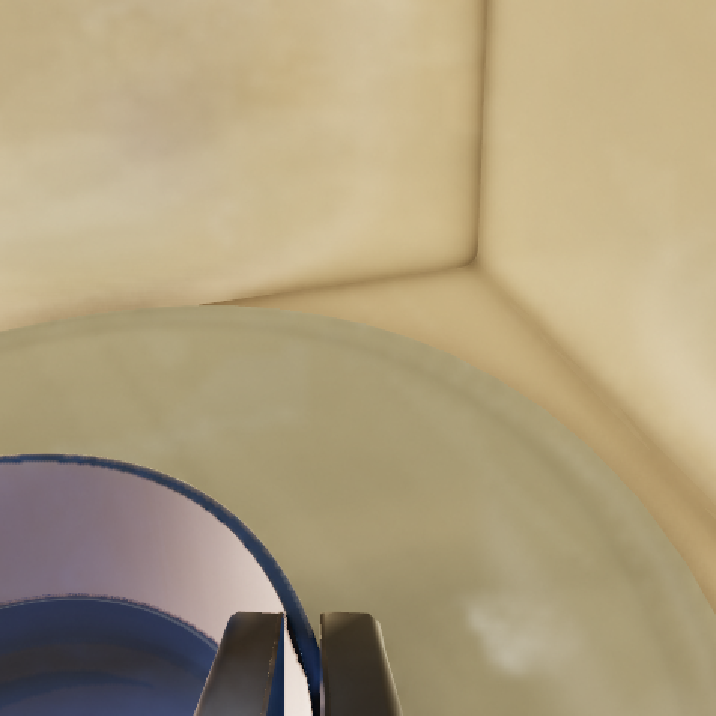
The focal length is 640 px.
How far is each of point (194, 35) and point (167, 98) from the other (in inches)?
1.04

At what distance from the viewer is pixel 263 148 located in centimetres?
27.4

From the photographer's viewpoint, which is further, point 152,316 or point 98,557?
point 152,316

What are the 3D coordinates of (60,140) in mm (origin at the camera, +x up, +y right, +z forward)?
(89, -122, 256)

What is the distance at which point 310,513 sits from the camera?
0.558ft

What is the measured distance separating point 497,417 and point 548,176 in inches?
3.69

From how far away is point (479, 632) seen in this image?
13.7 cm

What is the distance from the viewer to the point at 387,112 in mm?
277

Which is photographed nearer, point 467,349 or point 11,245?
point 467,349

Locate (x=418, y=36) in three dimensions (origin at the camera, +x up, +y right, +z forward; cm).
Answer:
(13.2, 2.5, 26.4)

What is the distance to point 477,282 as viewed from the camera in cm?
30.4

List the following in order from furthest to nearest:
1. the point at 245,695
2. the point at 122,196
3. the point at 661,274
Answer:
the point at 122,196 > the point at 661,274 > the point at 245,695

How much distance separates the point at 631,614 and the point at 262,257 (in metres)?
0.214

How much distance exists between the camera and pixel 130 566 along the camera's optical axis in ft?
0.367

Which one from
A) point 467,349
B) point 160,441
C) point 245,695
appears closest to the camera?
point 245,695

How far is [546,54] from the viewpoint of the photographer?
0.223 metres

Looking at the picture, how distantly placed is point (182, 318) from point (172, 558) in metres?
0.182

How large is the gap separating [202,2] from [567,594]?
0.238 metres

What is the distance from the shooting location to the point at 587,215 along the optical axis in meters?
0.213

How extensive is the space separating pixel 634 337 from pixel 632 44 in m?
0.082

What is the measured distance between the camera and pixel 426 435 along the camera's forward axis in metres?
0.196

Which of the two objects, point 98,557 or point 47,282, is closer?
point 98,557

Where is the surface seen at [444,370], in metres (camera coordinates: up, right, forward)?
(-0.004, 0.030, 0.225)
